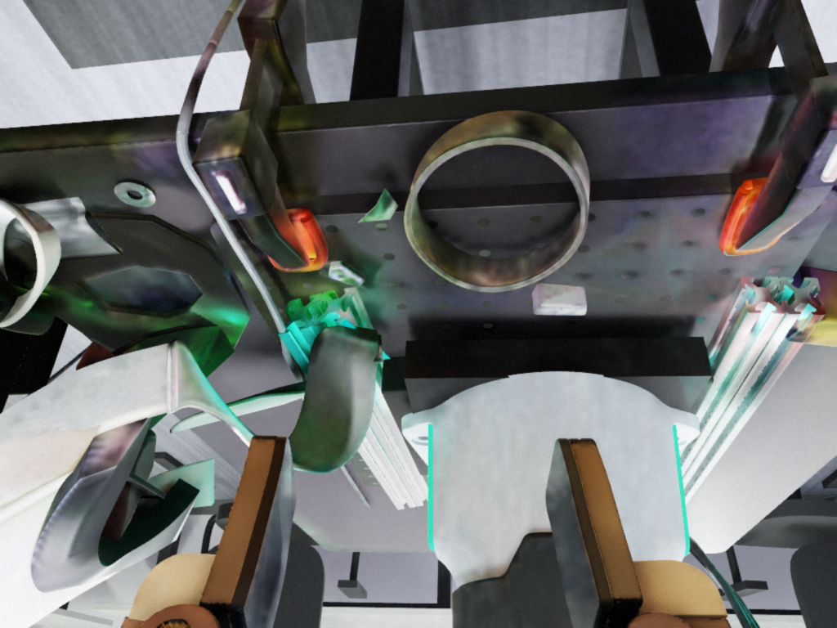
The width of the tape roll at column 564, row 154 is 7.8 cm.
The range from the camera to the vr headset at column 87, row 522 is 32.5 cm.
